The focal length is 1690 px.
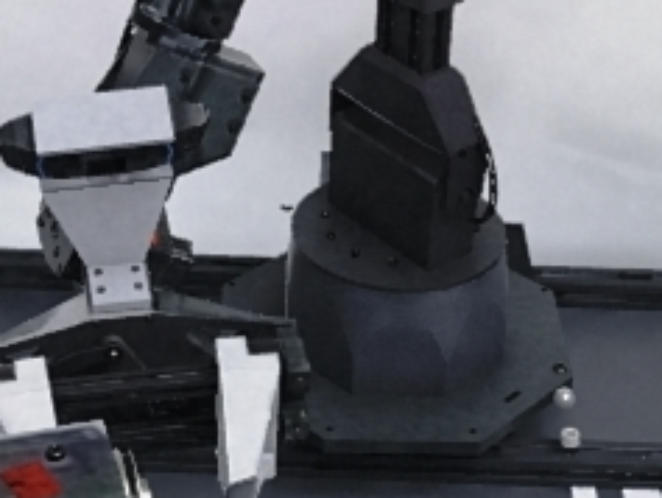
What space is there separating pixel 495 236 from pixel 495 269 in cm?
2.5

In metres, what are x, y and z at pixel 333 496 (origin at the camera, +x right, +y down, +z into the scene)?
(0.001, 0.140, 0.958)

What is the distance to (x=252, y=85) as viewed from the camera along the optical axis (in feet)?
2.62

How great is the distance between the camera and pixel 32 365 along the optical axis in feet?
2.26

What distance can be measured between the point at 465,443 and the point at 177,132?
312 mm

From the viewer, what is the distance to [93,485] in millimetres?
376

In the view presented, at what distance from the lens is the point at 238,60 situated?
2.632 ft

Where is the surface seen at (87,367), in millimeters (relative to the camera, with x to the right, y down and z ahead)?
(-104, 51, 723)

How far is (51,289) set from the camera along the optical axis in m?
1.10

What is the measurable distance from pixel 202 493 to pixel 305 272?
0.14m

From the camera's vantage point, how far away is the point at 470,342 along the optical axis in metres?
0.95

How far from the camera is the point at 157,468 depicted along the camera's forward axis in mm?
964

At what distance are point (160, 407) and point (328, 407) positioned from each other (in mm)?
215

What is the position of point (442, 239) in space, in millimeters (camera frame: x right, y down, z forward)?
(61, -5, 927)

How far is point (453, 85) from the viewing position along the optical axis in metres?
0.90

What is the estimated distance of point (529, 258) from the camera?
3.581ft
